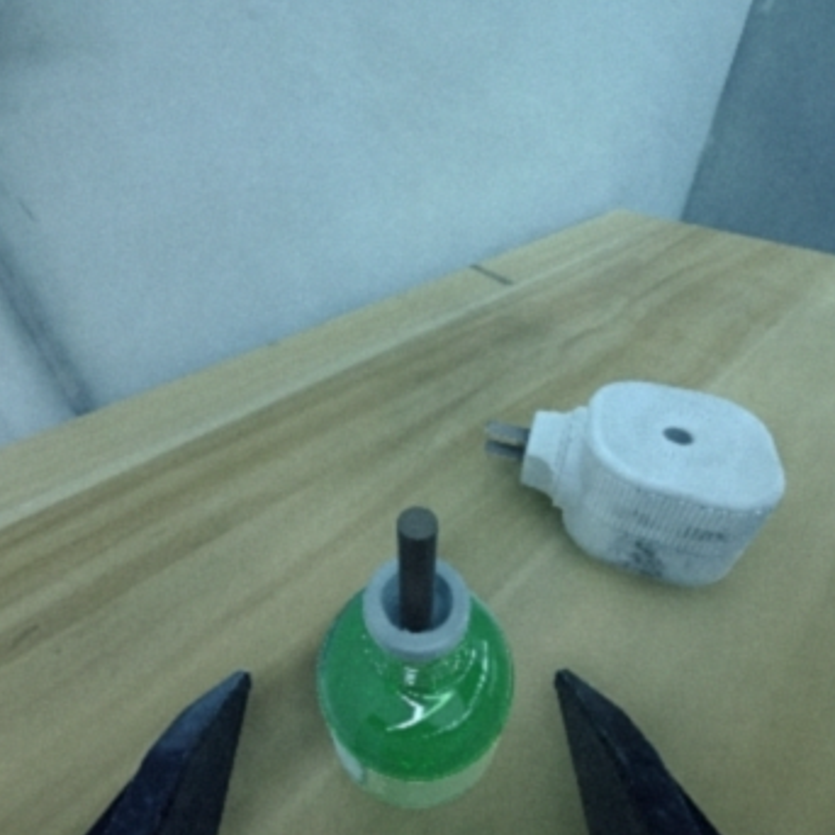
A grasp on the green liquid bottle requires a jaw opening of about 1.7 inches.
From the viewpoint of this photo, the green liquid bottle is 3.7 inches away.
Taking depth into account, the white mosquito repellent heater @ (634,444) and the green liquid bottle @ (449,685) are 3.5 inches apart.
